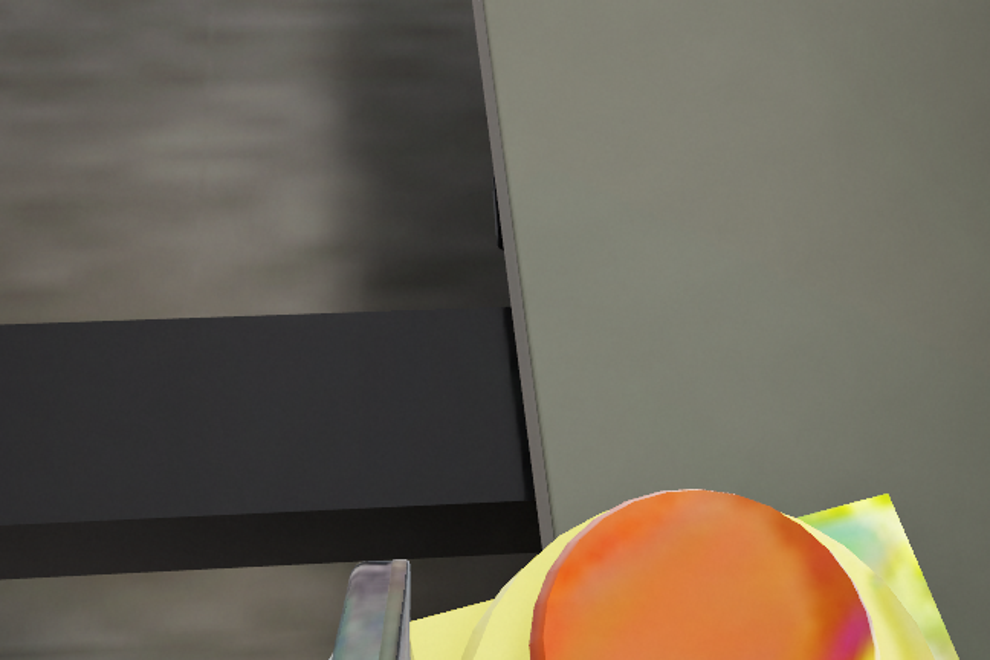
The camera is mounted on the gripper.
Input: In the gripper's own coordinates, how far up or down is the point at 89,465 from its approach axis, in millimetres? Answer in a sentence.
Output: The up/down move of the end effector in its own frame that lines it up with the point at 89,465 is 24 millimetres down.
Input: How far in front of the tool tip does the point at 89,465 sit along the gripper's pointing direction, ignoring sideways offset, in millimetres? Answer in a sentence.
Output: That'd be 123 millimetres.
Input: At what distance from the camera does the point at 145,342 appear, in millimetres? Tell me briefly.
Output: Somewhere near 309 millimetres.
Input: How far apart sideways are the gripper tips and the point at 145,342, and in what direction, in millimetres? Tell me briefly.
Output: 110 millimetres left to line up with the point at 145,342.
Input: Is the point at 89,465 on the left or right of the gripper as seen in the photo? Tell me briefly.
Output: Should be left.
